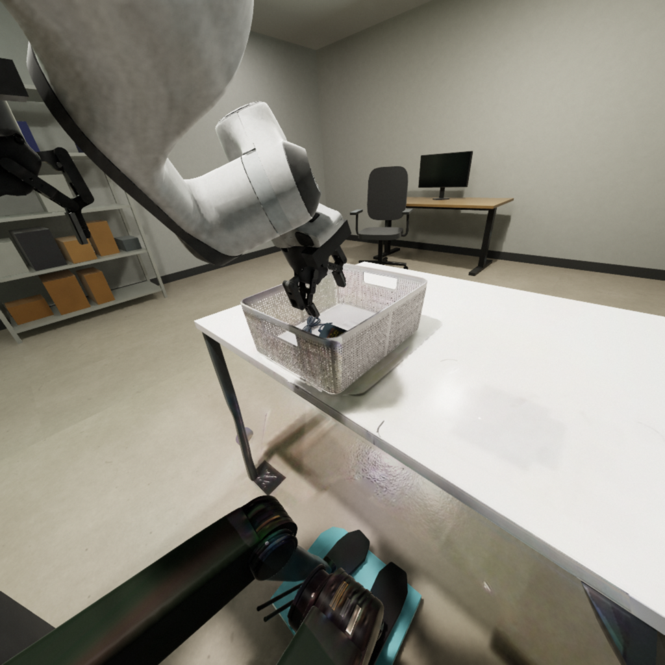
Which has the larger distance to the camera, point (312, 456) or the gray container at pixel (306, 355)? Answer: point (312, 456)
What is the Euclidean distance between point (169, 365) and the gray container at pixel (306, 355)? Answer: 73.3 in
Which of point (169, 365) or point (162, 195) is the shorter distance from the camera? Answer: point (162, 195)
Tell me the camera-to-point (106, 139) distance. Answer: 6.6 in
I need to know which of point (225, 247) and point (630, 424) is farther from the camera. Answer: point (630, 424)
